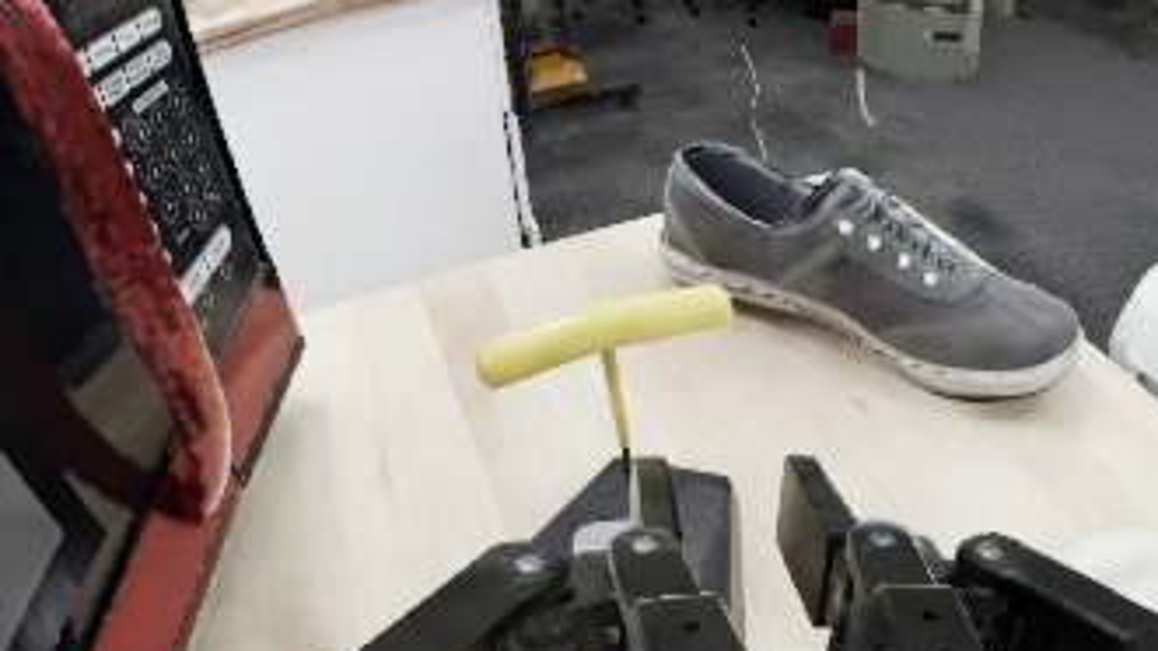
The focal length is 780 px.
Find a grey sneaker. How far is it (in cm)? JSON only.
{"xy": [844, 281], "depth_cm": 35.8}
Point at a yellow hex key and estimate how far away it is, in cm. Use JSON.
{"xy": [530, 341], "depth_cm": 22.3}
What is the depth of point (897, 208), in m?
0.357
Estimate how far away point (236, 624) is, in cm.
28.0
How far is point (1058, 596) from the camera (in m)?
0.105
